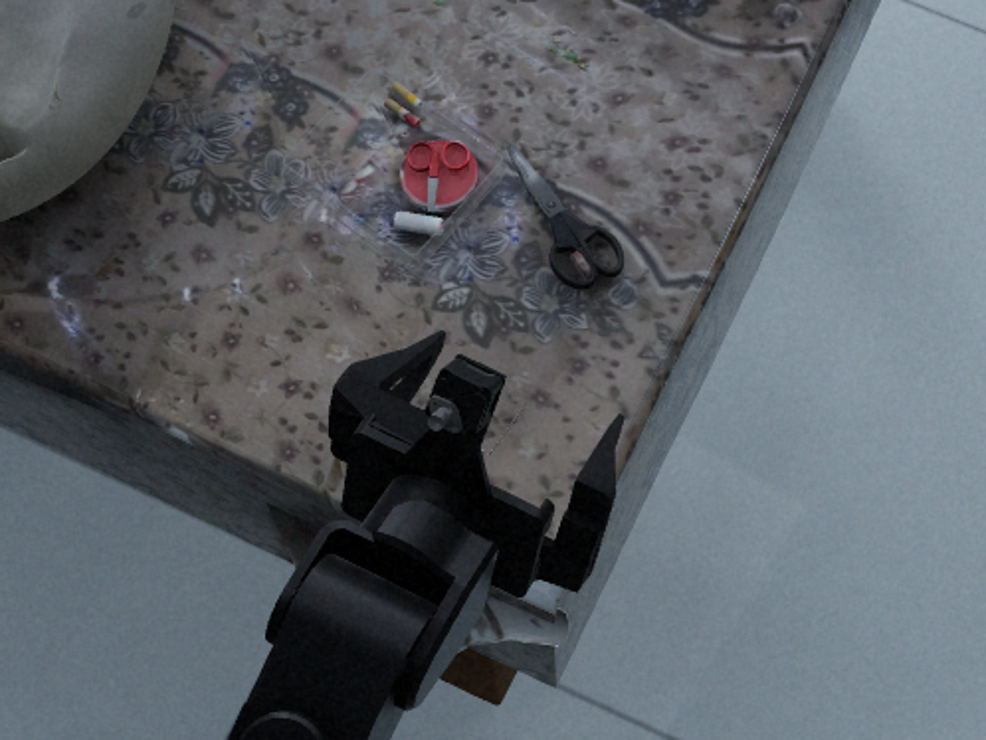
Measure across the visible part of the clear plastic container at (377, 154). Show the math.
True size ~ 10.9 cm
Opposite edges: (324, 116), (465, 218)
Apparent size = sqrt((465 - 324)**2 + (218 - 116)**2) = 174 px
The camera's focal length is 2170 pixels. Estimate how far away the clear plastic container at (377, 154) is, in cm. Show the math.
Depth = focal length * true size / apparent size = 2170 * 10.9 / 174 = 135.9 cm
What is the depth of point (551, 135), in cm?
132.9
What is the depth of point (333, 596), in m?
0.965
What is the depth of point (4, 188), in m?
1.203
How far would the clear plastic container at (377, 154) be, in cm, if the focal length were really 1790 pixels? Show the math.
Depth = focal length * true size / apparent size = 1790 * 10.9 / 174 = 112.1 cm
